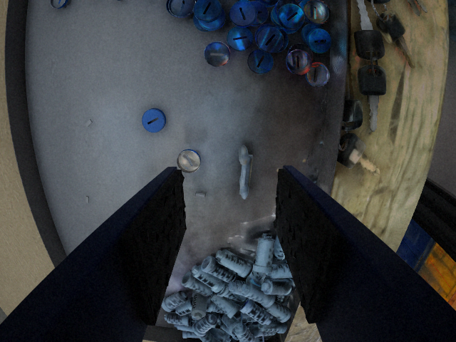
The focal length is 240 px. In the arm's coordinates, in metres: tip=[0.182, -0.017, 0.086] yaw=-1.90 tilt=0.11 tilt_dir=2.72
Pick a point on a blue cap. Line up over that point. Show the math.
Blue cap: at (263, 65)
Where the gripper would land: (230, 143)
Error right in the picture ≈ 0.022 m
Error up in the picture ≈ 0.055 m
Picture right, in the arm's axes = (cos(yaw), sin(yaw)) = (cos(-1.90), sin(-1.90)) = (-0.323, -0.946)
Picture up, in the arm's axes = (-sin(yaw), cos(yaw)) = (0.946, -0.323)
Move = error right × picture right + error up × picture up = 0.022 × (-0.323, -0.946) + 0.055 × (0.946, -0.323) = (0.045, -0.039) m
Goal = tip + move = (0.182, -0.017) + (0.045, -0.039) = (0.227, -0.056) m
Length of the move = √(0.045² + (-0.039)²) = 0.060 m
Lined up before the move (within 0.02 m)? 0.060 ≥ 0.02, so no
